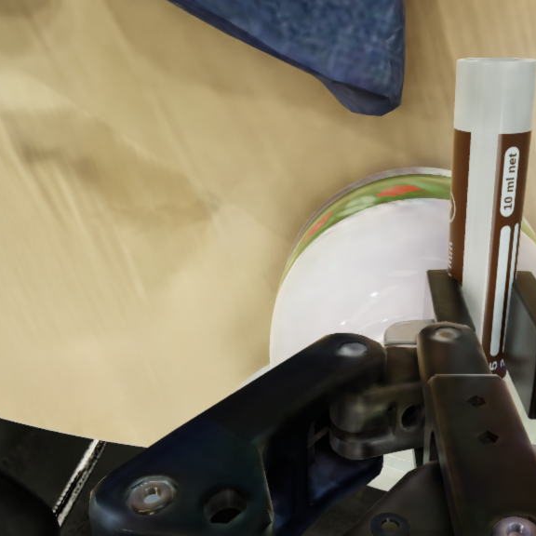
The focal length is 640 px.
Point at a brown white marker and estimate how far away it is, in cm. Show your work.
Location: (489, 134)
Endpoints: (449, 212), (522, 220)
Size in pixels = sqrt((522 - 449)^2 + (220 - 212)^2) = 73 px
Actual size ≈ 1.7 cm
Distance from the camera = focal length * actual size / size in pixels = 640 * 1.7 / 73 = 14.9 cm
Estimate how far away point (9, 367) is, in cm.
32.0
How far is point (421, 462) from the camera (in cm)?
12.4
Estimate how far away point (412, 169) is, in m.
0.27
